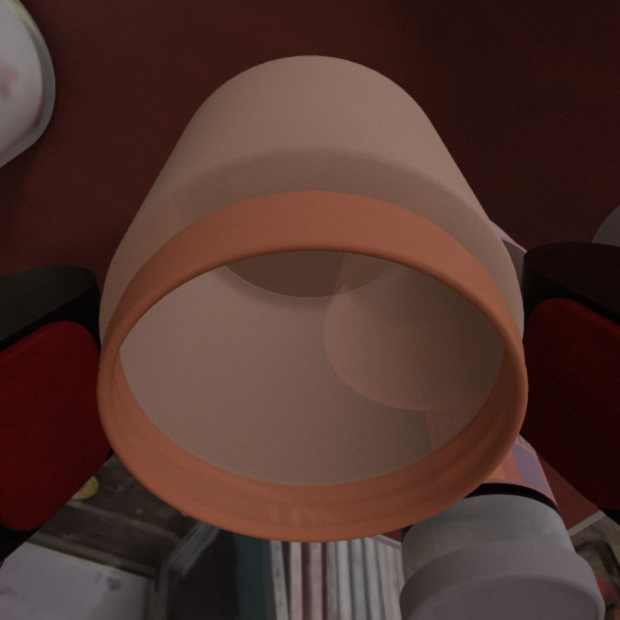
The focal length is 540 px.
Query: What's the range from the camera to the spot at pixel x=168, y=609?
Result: 147.1 centimetres
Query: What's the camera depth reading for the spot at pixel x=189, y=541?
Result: 149.9 centimetres
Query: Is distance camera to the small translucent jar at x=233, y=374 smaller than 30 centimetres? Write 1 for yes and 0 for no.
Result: 1
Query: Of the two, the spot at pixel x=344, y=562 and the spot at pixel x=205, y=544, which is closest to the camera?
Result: the spot at pixel x=344, y=562
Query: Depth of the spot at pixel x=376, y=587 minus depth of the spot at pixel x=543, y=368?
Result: 101.0 centimetres
